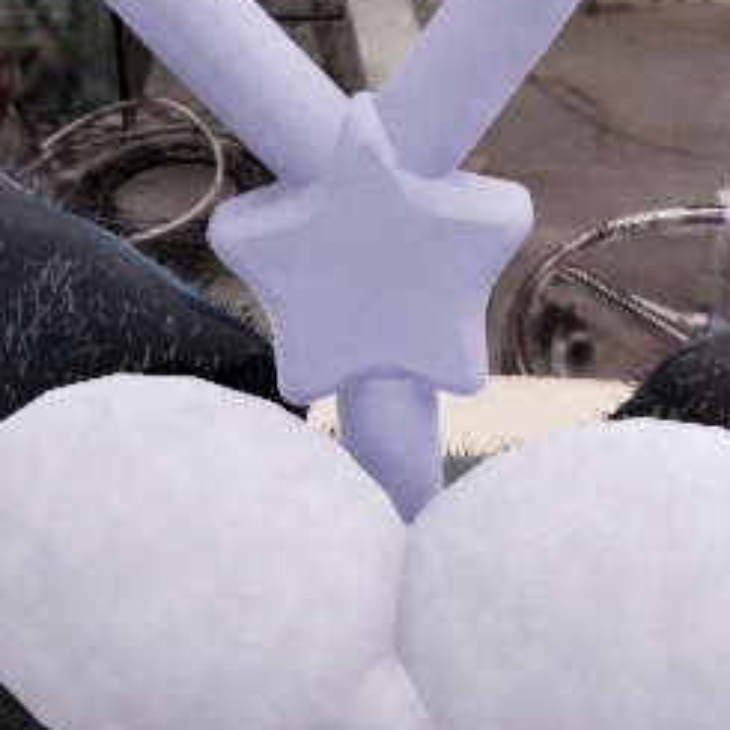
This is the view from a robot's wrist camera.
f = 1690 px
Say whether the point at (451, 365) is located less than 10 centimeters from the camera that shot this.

Yes

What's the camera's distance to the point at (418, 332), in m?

0.070 meters

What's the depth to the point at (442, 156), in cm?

6.7 centimeters

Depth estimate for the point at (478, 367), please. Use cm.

7.1 centimeters

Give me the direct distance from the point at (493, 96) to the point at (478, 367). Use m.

0.011 meters

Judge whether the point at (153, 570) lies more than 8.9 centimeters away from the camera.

No

